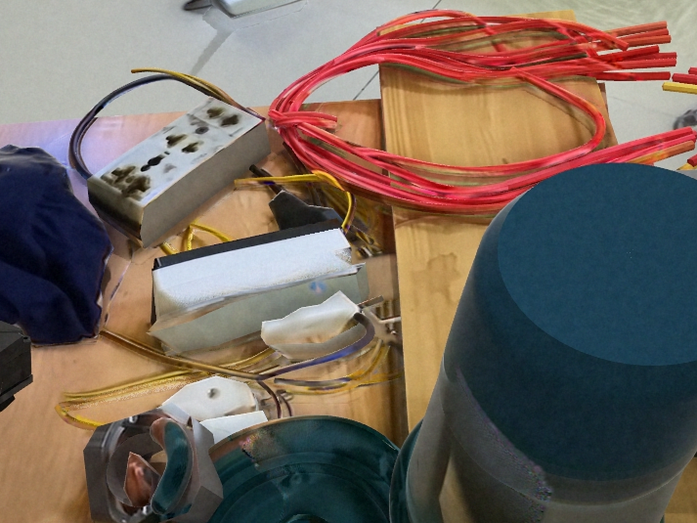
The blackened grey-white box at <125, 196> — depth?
Measured from the camera, the blackened grey-white box at <125, 196> is 54.1 cm away.

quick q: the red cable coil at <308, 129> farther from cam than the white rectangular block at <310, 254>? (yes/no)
Yes

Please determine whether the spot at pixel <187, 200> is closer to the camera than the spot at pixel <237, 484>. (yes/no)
No

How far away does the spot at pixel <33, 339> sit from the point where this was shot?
Relative to the camera, the spot at pixel <33, 339> sits at a depth of 50.6 cm.

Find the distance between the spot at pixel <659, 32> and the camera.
The depth of the spot at pixel <659, 32> is 61.4 cm.

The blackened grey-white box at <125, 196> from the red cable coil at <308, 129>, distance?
The estimated distance from the red cable coil at <308, 129> to the blackened grey-white box at <125, 196> is 12.8 cm.

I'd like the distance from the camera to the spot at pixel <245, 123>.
The z-distance from the camera to the spot at pixel <245, 123> is 58.3 cm.

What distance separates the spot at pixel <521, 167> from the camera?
The spot at pixel <521, 167> has a depth from the camera of 53.3 cm.

